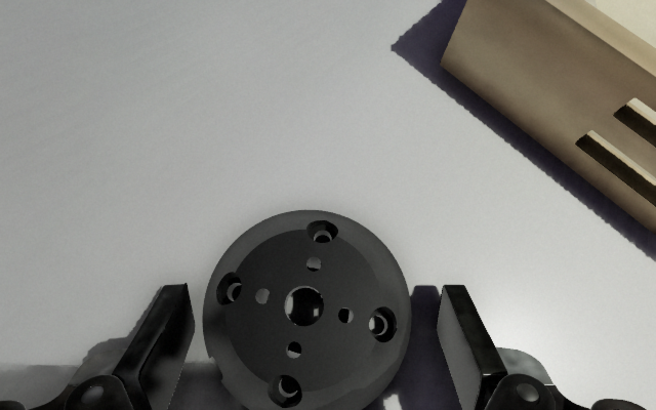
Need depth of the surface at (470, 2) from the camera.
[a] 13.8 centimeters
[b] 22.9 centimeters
a
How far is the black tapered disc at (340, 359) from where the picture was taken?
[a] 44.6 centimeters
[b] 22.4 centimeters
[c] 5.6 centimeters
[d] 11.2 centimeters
d
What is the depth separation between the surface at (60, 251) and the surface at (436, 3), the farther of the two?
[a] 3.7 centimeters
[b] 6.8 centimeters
a
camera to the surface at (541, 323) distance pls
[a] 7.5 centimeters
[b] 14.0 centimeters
b
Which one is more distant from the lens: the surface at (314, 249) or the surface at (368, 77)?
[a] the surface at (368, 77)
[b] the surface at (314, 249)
a
